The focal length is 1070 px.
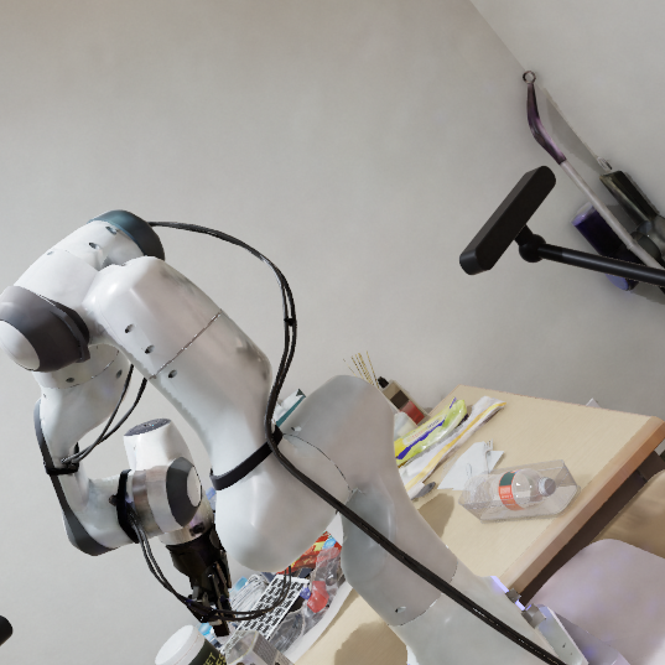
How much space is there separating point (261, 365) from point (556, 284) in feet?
5.296

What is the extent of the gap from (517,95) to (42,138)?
111.4 cm

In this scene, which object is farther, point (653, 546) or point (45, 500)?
point (45, 500)

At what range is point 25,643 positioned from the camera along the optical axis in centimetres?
234.2

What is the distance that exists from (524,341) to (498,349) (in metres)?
0.072

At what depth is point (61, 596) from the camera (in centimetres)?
235.8

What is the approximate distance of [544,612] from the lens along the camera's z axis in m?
1.258

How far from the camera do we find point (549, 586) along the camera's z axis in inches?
54.99

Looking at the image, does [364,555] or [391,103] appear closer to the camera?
[364,555]

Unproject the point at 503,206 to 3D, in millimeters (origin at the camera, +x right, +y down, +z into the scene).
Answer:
(196, -145, 1217)

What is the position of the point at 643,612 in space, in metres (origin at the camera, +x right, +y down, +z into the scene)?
(0.354, 0.319, 1.203)

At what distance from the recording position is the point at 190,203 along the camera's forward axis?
2409 mm

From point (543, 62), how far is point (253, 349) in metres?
1.610

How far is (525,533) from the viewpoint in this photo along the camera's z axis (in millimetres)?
1687

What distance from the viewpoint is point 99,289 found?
1.146 m

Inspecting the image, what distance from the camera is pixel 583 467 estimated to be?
172.2 cm

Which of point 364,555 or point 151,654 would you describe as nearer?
point 364,555
